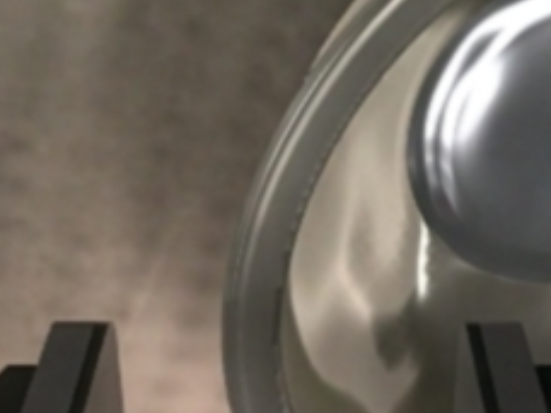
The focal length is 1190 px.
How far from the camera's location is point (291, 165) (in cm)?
14.2

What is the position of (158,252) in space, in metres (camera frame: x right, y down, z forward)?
(-0.020, 0.008, 0.210)

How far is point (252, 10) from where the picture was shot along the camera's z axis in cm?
18.9

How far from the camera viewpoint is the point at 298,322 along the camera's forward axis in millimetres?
191

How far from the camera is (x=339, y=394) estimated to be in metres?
0.198

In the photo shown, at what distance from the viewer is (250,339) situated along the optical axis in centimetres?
15.4

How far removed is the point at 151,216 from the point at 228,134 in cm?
2.0

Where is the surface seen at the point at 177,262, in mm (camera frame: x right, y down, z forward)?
(-17, 10, 211)

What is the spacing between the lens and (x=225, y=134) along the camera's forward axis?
0.656 ft

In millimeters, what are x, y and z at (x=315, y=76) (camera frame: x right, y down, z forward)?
(5, -15, 137)

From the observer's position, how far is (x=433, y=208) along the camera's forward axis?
210 mm

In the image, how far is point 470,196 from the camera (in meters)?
0.209

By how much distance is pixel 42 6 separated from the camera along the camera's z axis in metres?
0.184
